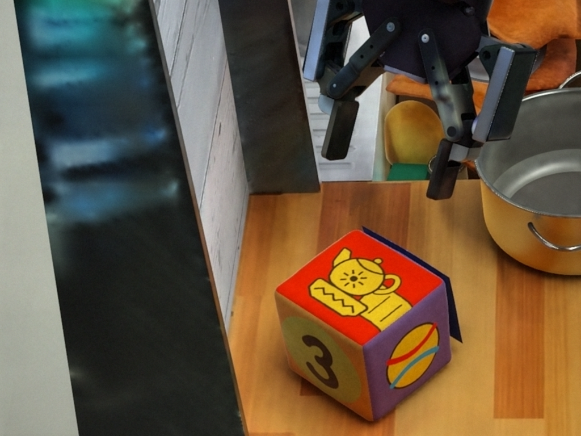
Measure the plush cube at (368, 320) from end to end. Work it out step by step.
Actual size ≈ 10.8 cm
Edge pixels: (300, 375), (434, 268)
Apparent size = √((434 - 300)² + (375 - 268)²) = 171 px
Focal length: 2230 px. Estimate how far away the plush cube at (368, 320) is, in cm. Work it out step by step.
Depth = focal length × actual size / apparent size = 2230 × 10.8 / 171 = 140.8 cm
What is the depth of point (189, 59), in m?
1.323
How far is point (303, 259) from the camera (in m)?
1.482
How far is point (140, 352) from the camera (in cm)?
116.5
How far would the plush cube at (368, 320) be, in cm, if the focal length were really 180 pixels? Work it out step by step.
Depth = focal length × actual size / apparent size = 180 × 10.8 / 171 = 11.4 cm
